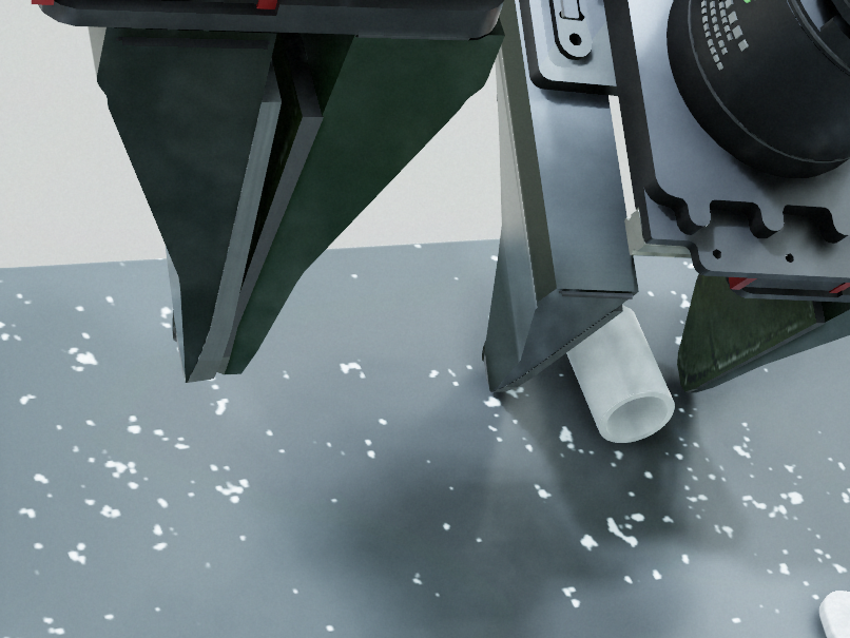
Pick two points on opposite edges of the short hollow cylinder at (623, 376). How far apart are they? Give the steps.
Actual size ≈ 2.1 cm
Endpoints: (583, 394), (655, 362)
Size in the image = √((655 - 583)² + (394 - 362)²) = 79 px
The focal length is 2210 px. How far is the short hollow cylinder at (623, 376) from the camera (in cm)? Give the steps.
Distance from the camera = focal length × actual size / size in the image = 2210 × 2.1 / 79 = 58.7 cm
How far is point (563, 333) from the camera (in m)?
0.54
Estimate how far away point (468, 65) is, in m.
0.30
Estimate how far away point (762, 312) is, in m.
0.57
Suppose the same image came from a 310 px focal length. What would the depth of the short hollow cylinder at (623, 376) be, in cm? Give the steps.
Distance from the camera = focal length × actual size / size in the image = 310 × 2.1 / 79 = 8.2 cm
